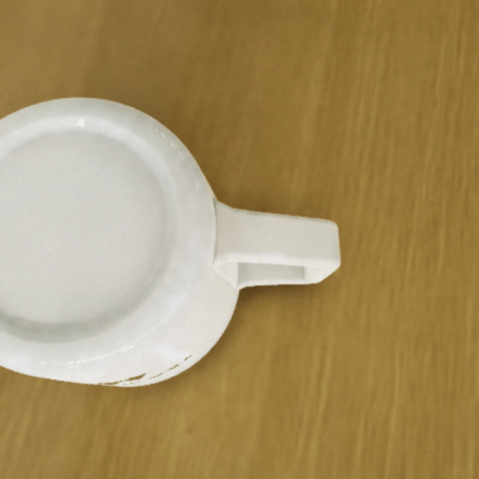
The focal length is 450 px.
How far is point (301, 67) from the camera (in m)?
0.223
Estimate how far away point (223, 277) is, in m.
0.142
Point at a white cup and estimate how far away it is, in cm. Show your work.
Position in the image: (66, 232)
Opposite edges: (51, 378), (184, 146)
Span in pixels = √((184 − 51)² + (378 − 146)²) = 267 px
Physical span ≈ 6.6 cm
Depth = focal length × physical span / span in pixels = 450 × 6.6 / 267 = 11.1 cm
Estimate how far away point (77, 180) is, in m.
0.118
